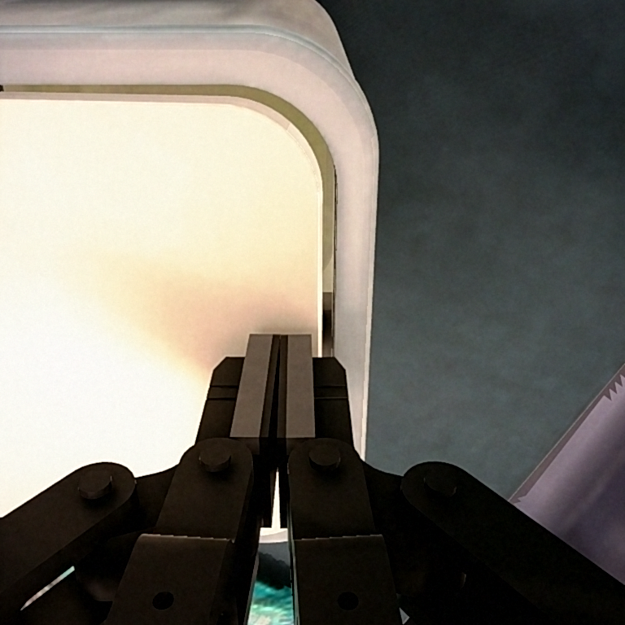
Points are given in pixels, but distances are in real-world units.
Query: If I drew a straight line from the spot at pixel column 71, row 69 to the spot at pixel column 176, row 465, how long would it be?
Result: 7.8 cm
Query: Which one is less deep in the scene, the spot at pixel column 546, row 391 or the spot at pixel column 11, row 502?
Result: the spot at pixel column 11, row 502
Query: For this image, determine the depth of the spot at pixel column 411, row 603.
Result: 11.2 cm
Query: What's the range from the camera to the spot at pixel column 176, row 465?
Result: 11.7 cm
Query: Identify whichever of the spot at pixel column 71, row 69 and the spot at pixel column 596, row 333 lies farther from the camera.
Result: the spot at pixel column 596, row 333
